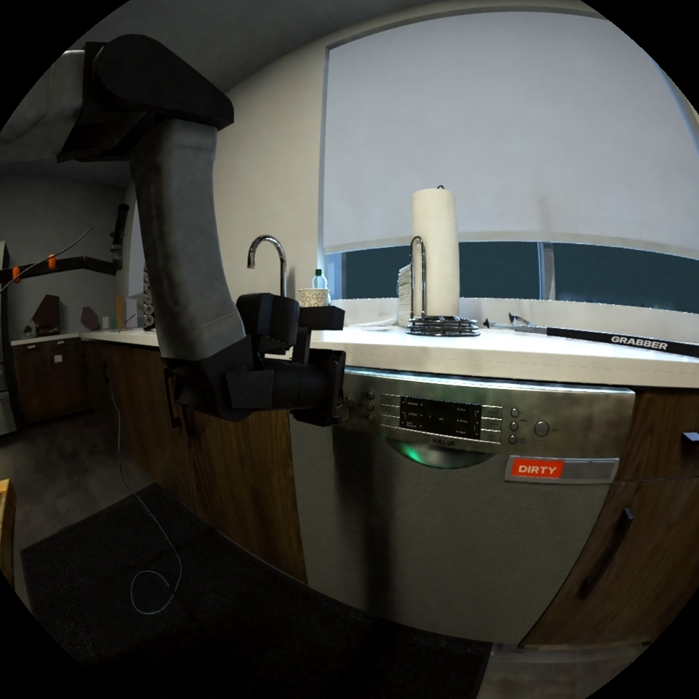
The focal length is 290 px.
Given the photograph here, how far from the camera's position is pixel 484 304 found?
87.6 cm

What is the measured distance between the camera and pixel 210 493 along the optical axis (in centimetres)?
80.8

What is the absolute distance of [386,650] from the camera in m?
0.485

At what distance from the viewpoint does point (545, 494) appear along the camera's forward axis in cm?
31.7

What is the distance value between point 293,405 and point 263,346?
84 mm

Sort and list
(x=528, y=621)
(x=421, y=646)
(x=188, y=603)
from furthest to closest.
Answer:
(x=188, y=603) → (x=421, y=646) → (x=528, y=621)

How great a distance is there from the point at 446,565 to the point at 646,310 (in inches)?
38.66

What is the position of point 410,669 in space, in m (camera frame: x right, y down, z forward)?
(0.158, 0.859, 0.407)

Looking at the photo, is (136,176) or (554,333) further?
(554,333)

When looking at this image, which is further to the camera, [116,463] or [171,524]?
[116,463]

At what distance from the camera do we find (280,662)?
0.434m

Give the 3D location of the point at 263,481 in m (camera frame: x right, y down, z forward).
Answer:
(-0.214, 0.328, 0.640)

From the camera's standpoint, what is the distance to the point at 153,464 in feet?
3.713

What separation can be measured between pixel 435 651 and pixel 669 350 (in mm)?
923

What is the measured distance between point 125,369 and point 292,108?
5.413ft

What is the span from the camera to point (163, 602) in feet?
1.808

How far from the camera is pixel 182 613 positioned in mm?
534
